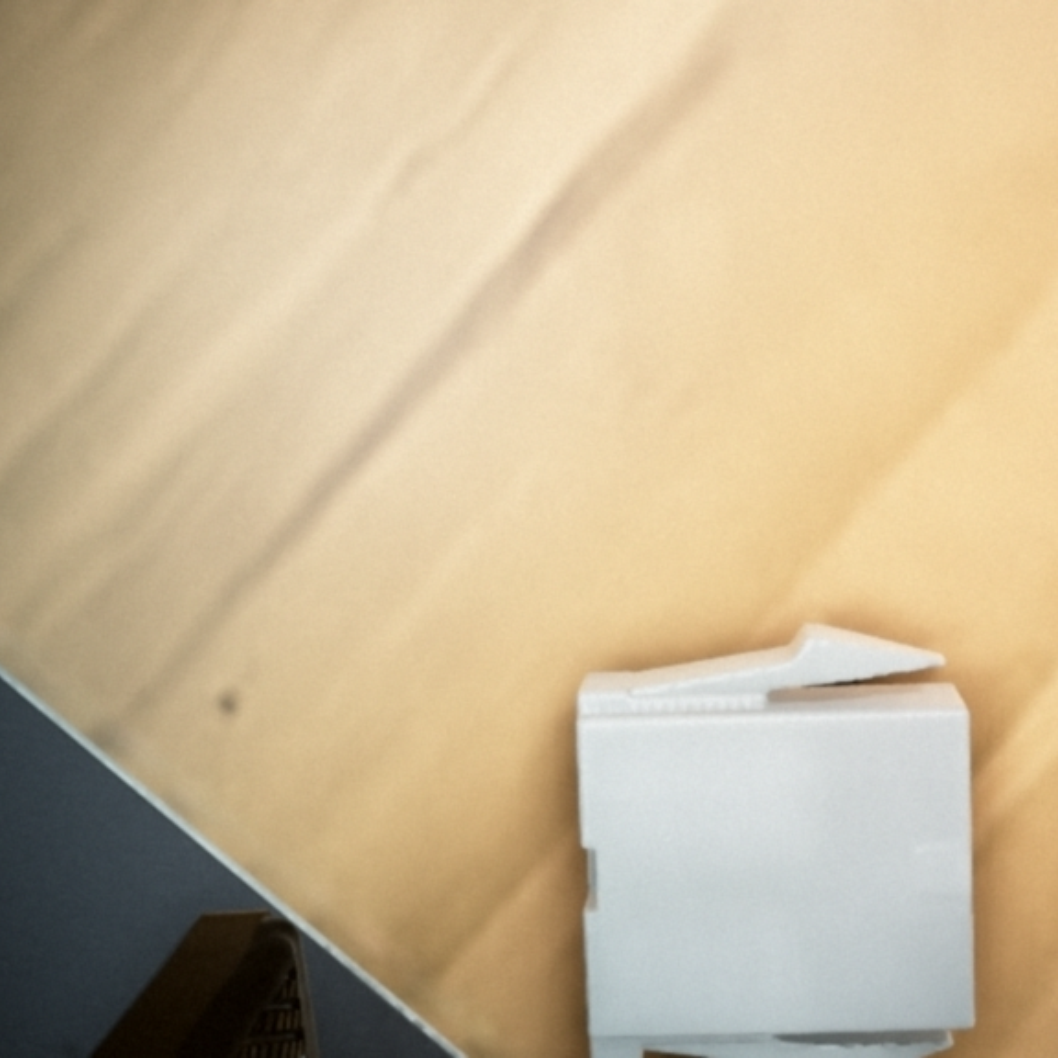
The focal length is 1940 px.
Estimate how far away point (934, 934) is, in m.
0.129
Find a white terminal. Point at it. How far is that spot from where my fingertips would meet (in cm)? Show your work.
Where the fingertips would meet: at (800, 1010), depth ≈ 11.9 cm
White terminal: at (783, 908), depth ≈ 12.9 cm
Forward = object depth - fingertip depth = 12.9 - 11.9 = 1.0 cm
Right of the fingertips ≈ -0.1 cm
Down from the fingertips ≈ -0.4 cm
Straight-line distance = sqrt(forward^2 + right^2 + down^2) = sqrt(1.0^2 + (-0.1)^2 + (-0.4)^2) = 1.1 cm
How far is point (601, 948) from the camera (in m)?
0.130
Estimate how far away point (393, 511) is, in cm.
13.7
